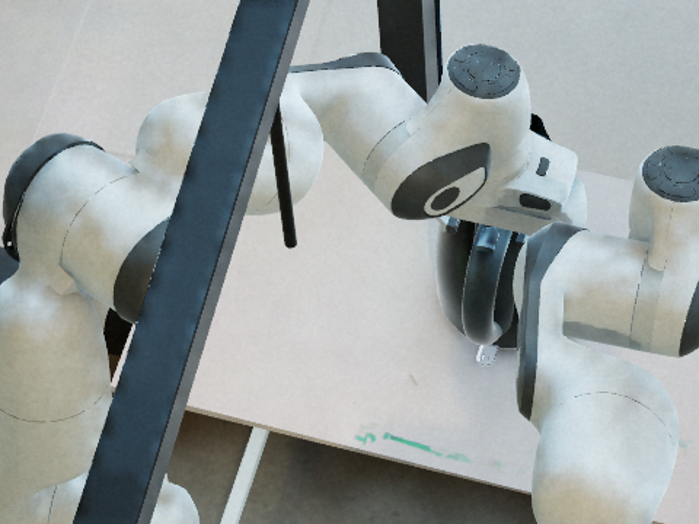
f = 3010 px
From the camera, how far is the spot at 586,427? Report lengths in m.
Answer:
2.38 m
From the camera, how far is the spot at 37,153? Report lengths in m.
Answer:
2.60 m
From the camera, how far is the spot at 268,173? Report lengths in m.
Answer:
2.62 m
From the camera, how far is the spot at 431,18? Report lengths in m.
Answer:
3.32 m
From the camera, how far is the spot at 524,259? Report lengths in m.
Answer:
2.65 m
